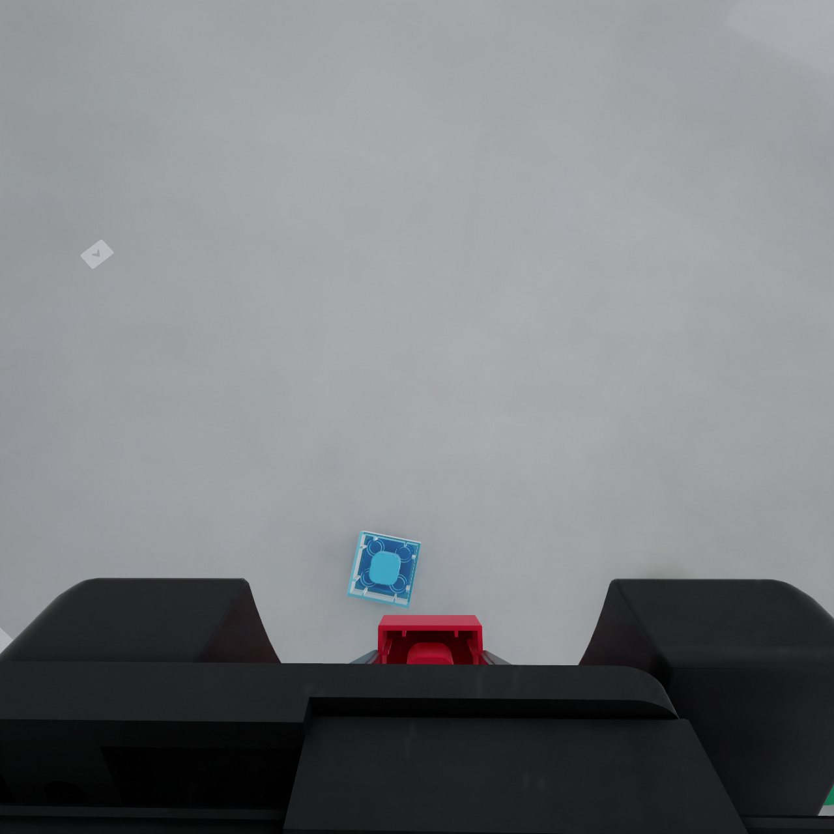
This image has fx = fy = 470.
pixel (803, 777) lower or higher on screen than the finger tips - lower
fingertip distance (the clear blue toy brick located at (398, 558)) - 9.5 centimetres
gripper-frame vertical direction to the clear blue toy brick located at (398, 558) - down
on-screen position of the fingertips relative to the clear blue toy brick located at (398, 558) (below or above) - below
